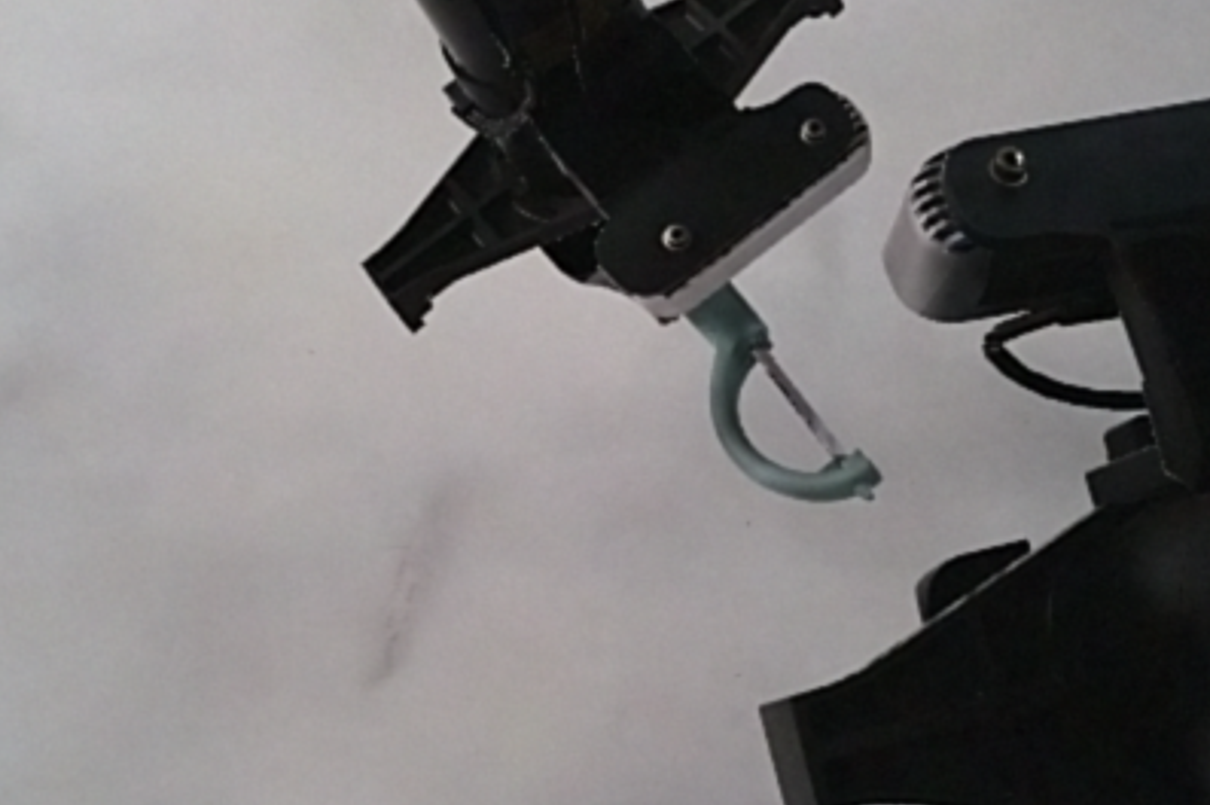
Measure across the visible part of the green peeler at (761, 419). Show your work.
True span: about 2.8 cm
Endpoints: (725, 448), (798, 391)
Span in pixels = sqrt((798 - 725)^2 + (448 - 391)^2) = 93 px
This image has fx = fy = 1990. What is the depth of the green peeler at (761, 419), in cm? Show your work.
Distance = focal length * true span / span in pixels = 1990 * 2.8 / 93 = 59.9 cm
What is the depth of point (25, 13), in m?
0.908
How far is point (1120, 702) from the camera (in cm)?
33.4
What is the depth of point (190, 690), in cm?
60.7
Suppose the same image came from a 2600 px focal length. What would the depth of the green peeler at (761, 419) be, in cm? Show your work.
Distance = focal length * true span / span in pixels = 2600 * 2.8 / 93 = 78.3 cm
